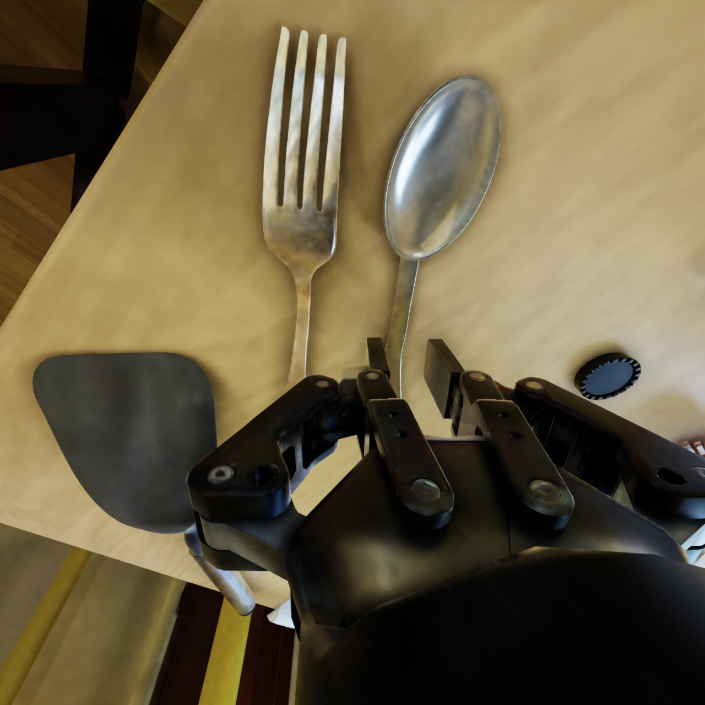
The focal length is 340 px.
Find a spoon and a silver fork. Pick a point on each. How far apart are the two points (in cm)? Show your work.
Spoon: at (442, 153), depth ~ 12.2 cm
Silver fork: at (311, 245), depth ~ 12.9 cm
Offset across the image ~ 5.6 cm
Depth offset = 12.9 - 12.2 = 0.7 cm
Total distance = sqrt(offset across the image**2 + depth offset**2) = sqrt(5.6**2 + 0.7**2) = 5.6 cm
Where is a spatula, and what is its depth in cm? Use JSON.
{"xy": [124, 464], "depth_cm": 19.5}
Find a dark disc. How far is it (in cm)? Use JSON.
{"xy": [596, 372], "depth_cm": 18.8}
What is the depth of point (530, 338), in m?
0.18
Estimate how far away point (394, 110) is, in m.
0.12
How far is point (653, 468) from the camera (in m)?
0.09
